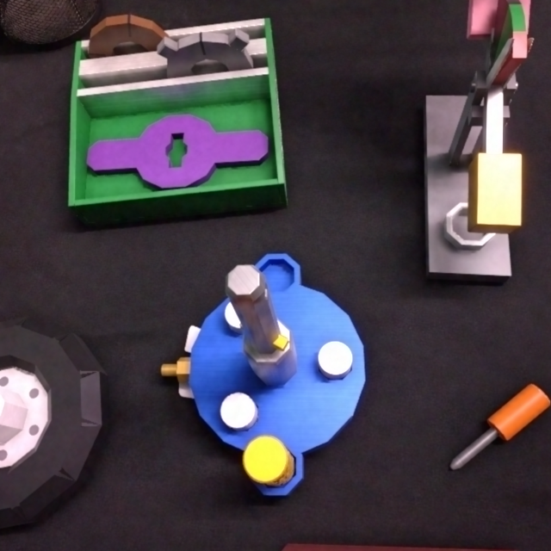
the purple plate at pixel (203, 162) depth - 36.4 cm
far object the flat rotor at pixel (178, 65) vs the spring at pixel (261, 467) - the flat rotor
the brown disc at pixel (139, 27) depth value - 36.7 cm
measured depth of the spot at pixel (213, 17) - 44.5 cm
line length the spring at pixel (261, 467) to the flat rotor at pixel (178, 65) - 26.4 cm
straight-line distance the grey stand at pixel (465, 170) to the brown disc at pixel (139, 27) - 23.6 cm
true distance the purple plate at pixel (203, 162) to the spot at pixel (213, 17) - 15.7 cm
